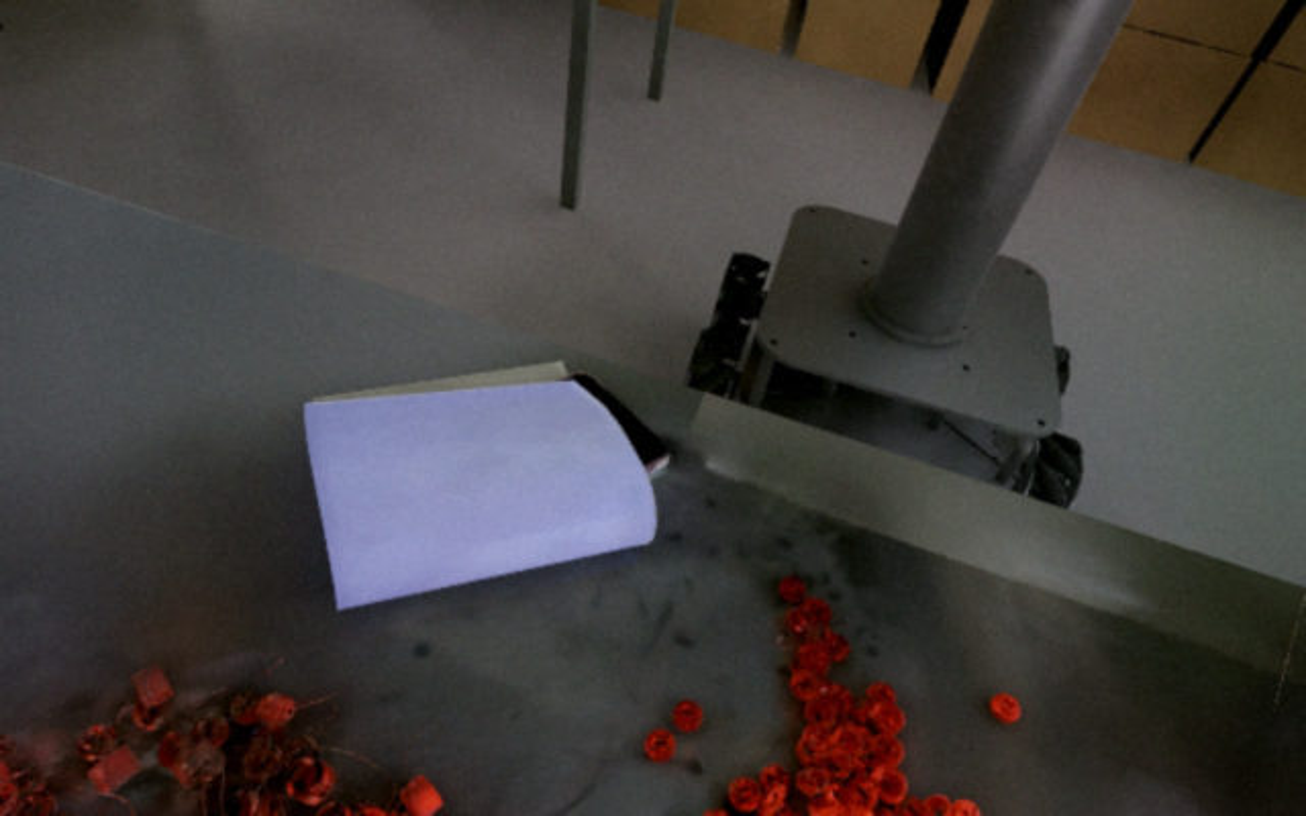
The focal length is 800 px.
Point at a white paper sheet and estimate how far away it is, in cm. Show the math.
Position in the image: (537, 496)
Edges: (318, 505), (632, 448)
Apparent span = sqrt((632 - 318)^2 + (505 - 448)^2) = 319 px
Actual span: about 15.0 cm
Distance = focal length * actual span / apparent span = 800 * 15.0 / 319 = 37.6 cm
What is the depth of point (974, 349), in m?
1.31
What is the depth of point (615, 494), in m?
0.39
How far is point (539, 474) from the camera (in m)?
0.39
